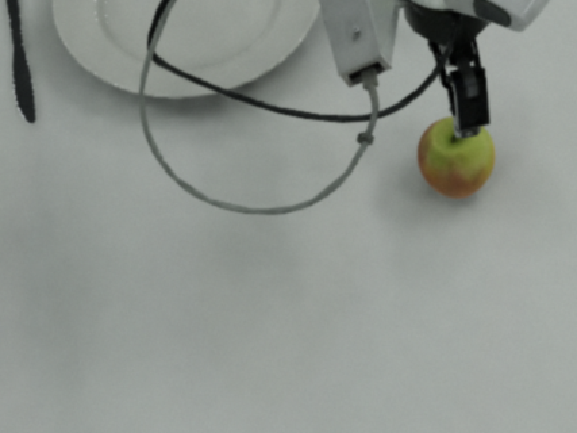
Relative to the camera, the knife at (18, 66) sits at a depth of 1.77 meters.
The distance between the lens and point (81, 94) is 1.75 meters.
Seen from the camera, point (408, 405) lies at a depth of 1.55 meters.
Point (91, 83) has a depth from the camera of 1.76 meters.
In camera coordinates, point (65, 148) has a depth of 1.72 meters.
